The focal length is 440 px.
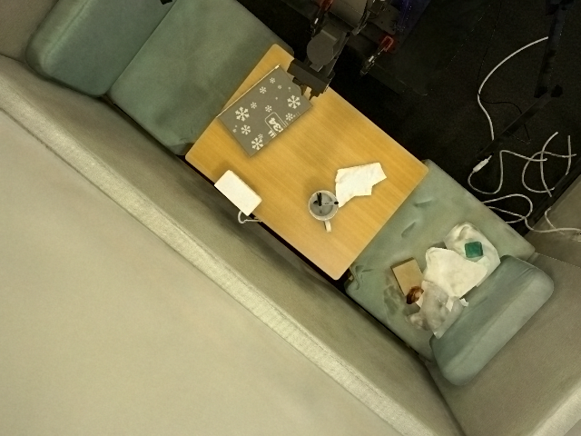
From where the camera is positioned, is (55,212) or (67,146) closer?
(55,212)

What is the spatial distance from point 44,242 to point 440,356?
1.352m

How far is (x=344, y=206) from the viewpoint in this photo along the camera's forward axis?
1438 mm

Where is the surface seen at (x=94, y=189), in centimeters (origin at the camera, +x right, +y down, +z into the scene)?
(-50.0, -7.3, 112.3)

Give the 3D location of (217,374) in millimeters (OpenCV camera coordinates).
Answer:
(-128, 275, 772)

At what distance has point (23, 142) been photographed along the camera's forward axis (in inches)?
41.68

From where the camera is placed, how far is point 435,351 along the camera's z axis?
1.653 metres

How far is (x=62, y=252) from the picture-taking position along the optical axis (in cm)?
75.7

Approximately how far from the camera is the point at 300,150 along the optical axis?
1431mm

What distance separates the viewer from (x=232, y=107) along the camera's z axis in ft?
4.653

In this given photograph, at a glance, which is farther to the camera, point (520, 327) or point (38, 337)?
point (520, 327)

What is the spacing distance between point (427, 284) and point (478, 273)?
7.51 inches

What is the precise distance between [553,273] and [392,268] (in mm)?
550

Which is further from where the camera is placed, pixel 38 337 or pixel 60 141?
pixel 60 141

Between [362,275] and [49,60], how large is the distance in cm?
132.3

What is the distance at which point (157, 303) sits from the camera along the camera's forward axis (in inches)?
33.05

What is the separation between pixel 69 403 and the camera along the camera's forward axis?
0.498 m
